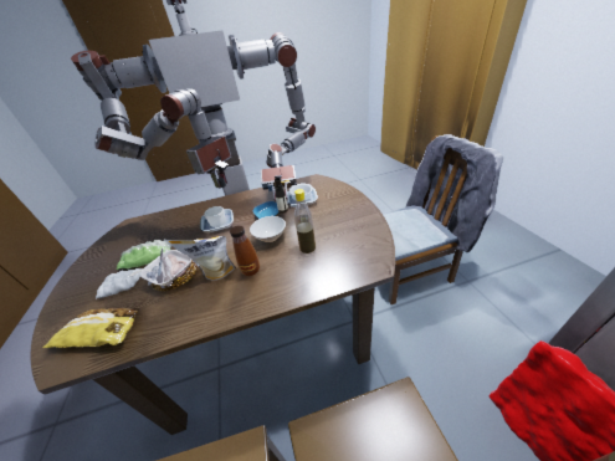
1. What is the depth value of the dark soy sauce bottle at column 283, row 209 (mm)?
Looks like 1111mm.
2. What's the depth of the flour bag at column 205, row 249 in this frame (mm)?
854mm, roughly.
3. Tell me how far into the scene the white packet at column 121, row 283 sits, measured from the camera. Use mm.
Approximately 920mm.
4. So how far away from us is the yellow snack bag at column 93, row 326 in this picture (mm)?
About 777mm from the camera.
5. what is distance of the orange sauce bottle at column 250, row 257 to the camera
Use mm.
871mm from the camera.
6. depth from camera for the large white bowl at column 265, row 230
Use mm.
1095mm or so.
